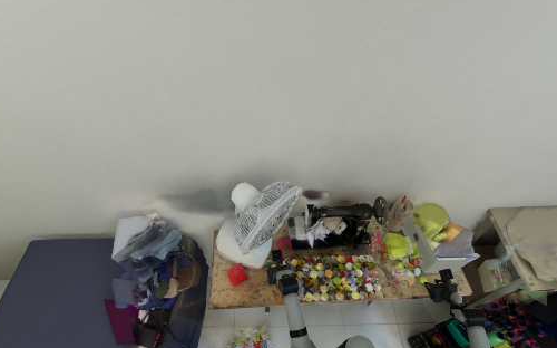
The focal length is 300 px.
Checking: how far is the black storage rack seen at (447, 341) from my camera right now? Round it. Around 5ft.
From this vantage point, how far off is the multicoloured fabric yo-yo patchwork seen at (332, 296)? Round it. That's 4ft.
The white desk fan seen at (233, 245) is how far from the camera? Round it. 5ft or so.
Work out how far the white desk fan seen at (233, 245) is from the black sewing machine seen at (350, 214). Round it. My estimate is 2ft.
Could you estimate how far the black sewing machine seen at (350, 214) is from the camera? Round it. I'd say 4ft.
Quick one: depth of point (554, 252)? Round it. Close to 5ft.
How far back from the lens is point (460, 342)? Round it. I'd estimate 5ft.
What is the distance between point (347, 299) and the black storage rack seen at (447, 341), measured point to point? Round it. Approximately 2ft.
